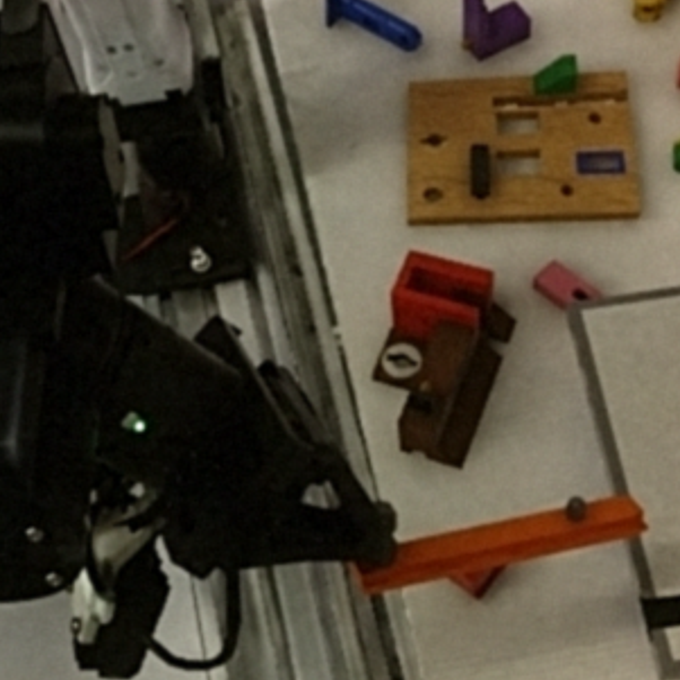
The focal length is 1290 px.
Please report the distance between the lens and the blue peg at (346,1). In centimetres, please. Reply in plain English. Looking through the camera, the blue peg at (346,1) is about 99.0 centimeters away.
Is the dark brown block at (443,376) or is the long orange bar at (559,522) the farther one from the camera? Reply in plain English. For the dark brown block at (443,376) versus the long orange bar at (559,522), the deeper object is the dark brown block.
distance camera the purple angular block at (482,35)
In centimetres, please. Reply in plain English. From the viewpoint of this photo, the purple angular block at (482,35) is 95.8 centimeters away.
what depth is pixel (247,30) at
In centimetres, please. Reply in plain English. Seen from the camera, pixel (247,30) lies at a depth of 104.3 centimeters.
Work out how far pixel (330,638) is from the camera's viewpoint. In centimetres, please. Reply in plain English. In this image, the depth of pixel (330,638) is roughly 76.0 centimeters.
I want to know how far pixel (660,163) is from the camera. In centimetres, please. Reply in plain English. In this image, the depth of pixel (660,163) is roughly 92.1 centimeters.
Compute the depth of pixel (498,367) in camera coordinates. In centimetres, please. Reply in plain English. The distance between the lens and pixel (498,367) is 84.7 centimeters.
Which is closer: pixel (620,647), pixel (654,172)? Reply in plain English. Of pixel (620,647) and pixel (654,172), the camera is closer to pixel (620,647).
